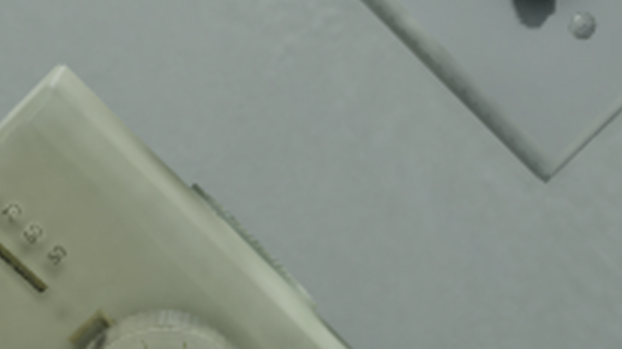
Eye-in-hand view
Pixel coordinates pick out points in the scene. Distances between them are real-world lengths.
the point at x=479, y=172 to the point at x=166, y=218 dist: 9.7 centimeters
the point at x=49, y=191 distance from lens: 18.1 centimeters
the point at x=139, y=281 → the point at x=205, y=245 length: 1.8 centimeters
